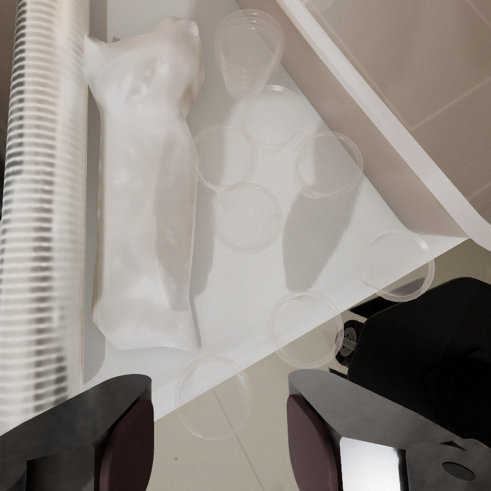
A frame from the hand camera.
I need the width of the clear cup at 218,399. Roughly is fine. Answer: 0.05 meters
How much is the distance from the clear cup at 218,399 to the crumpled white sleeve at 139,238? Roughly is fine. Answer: 0.12 meters
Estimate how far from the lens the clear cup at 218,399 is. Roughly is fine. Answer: 0.17 meters
